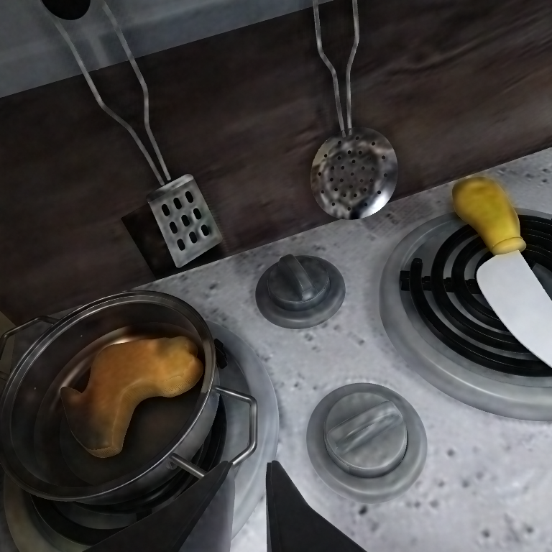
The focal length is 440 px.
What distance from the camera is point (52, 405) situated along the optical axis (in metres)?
0.217

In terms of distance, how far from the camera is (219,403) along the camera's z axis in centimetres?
20.7

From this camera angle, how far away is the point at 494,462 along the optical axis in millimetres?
189

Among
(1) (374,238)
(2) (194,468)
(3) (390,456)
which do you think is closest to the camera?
(2) (194,468)

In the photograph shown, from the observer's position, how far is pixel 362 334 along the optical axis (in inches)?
9.47

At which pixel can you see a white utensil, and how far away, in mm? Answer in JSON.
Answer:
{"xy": [490, 212], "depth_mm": 239}

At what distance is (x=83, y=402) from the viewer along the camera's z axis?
199 mm

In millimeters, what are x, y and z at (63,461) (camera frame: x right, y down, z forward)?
(-96, 84, 200)

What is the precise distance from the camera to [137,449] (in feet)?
0.648

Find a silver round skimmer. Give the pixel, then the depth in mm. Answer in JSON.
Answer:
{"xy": [382, 164], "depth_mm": 260}

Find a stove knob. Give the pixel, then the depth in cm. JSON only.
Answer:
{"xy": [364, 453], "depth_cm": 18.8}

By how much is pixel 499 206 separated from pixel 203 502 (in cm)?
22.6

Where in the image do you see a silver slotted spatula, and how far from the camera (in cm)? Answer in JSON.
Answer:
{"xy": [168, 197], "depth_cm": 23.5}

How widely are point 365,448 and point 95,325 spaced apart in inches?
5.68

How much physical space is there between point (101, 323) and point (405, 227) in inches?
7.57

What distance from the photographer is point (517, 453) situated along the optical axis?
0.622 ft

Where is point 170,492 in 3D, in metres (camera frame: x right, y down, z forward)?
(-0.044, 0.091, 0.187)

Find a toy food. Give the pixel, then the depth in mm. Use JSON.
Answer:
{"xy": [123, 383], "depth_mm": 200}

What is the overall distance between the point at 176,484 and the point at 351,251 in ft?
0.548

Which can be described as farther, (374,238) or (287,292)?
(374,238)

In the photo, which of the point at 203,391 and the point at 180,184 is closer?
the point at 203,391

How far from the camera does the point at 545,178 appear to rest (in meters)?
0.296
